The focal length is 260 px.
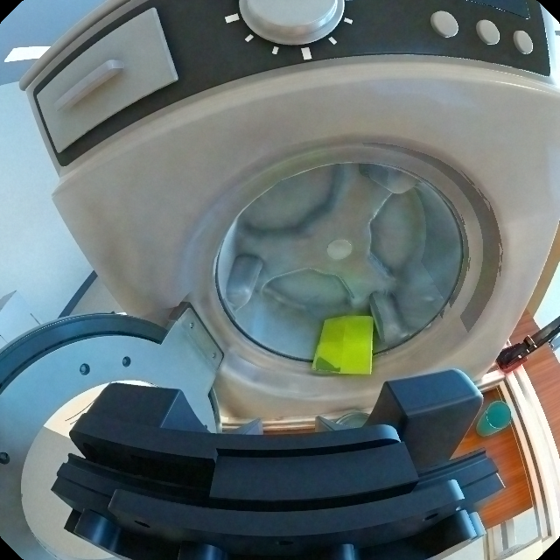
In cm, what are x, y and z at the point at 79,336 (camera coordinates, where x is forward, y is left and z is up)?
(11.8, 11.6, -3.3)

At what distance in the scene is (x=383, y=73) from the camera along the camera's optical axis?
0.09 meters

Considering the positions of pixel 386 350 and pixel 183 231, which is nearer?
pixel 183 231

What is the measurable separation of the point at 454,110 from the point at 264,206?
20.5 centimetres

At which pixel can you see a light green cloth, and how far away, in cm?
[334, 347], 29.1 cm

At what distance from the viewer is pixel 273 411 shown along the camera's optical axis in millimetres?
309

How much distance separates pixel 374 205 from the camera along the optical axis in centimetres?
24.5

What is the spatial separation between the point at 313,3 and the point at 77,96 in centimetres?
13.1

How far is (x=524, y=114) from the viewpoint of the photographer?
0.08m

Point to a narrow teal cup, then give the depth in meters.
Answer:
(489, 425), 0.211 meters

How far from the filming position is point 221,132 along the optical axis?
0.362ft

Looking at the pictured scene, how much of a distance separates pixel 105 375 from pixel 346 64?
21.9 cm

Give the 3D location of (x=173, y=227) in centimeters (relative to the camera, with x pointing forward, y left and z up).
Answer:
(14.5, 6.3, 3.2)

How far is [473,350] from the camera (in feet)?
0.73

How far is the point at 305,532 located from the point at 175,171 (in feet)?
0.48

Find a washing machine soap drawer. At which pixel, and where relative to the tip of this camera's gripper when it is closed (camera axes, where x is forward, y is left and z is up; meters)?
(145, 71), offset (-0.048, 0.076, 0.196)

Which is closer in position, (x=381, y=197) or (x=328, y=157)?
(x=328, y=157)

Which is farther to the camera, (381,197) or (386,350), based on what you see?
(386,350)

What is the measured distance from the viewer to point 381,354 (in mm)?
283

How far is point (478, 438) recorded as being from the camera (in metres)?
0.24
